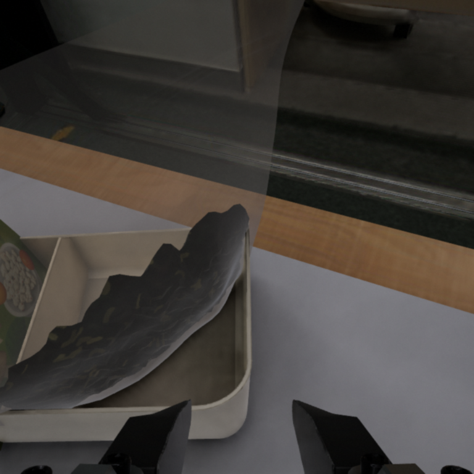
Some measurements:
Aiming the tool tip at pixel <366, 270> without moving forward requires 0.107 m right and 0.040 m up.
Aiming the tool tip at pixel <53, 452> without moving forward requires 0.121 m left and 0.075 m down.
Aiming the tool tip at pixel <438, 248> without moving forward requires 0.172 m right and 0.059 m up.
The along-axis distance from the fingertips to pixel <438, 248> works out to 0.215 m.
